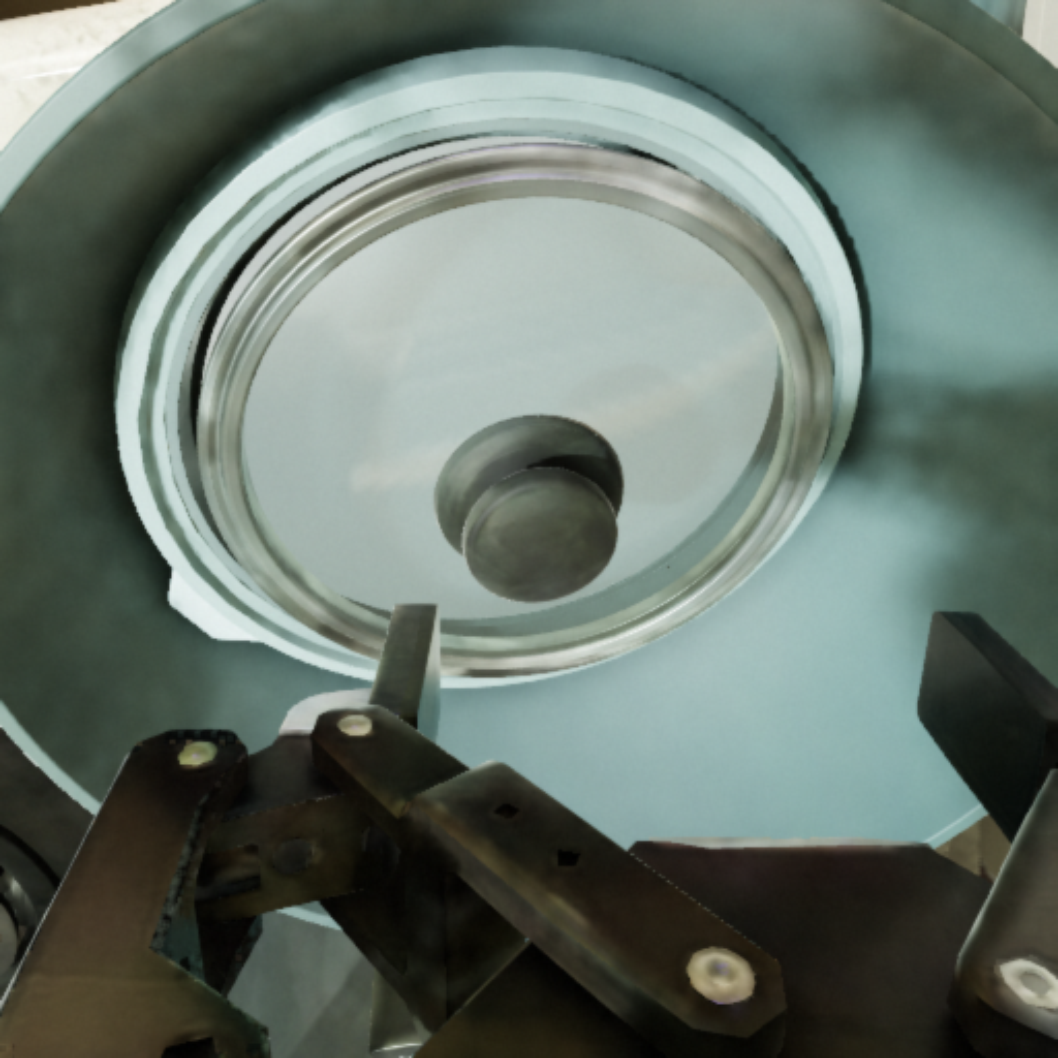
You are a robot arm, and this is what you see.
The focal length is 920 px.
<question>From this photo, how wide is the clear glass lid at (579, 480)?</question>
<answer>around 7.2 inches</answer>
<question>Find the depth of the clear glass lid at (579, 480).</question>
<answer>around 9.6 inches</answer>
